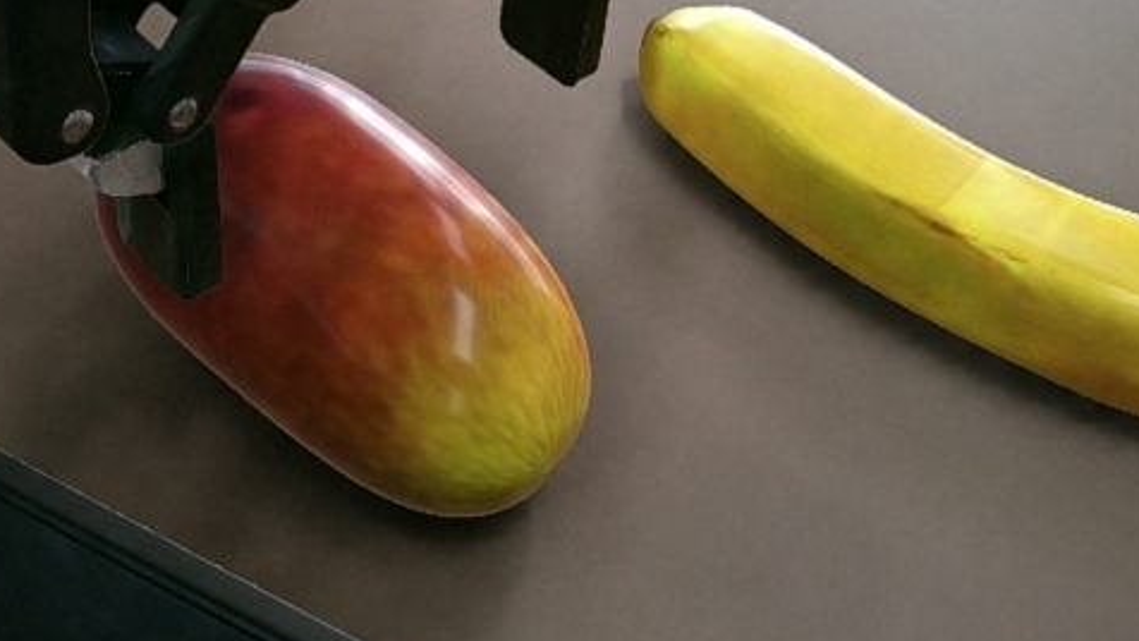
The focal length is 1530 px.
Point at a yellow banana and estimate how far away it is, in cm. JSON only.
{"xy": [929, 197], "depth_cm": 33.1}
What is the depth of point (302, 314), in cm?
28.7
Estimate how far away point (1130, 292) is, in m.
0.315
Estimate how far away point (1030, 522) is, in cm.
31.9
